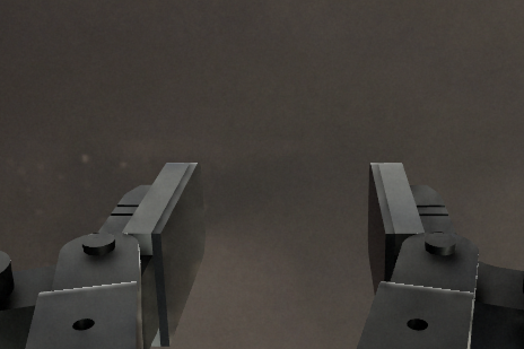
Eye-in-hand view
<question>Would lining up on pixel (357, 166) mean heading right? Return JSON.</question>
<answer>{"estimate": true}</answer>
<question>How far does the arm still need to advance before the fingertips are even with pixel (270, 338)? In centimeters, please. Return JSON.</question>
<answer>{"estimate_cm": 19.4}</answer>
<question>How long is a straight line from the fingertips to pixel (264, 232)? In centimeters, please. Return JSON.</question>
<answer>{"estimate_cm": 21.9}</answer>
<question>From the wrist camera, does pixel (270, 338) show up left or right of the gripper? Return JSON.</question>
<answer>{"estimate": "left"}</answer>
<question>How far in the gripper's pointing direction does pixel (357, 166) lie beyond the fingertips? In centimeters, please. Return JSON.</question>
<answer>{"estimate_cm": 19.6}</answer>
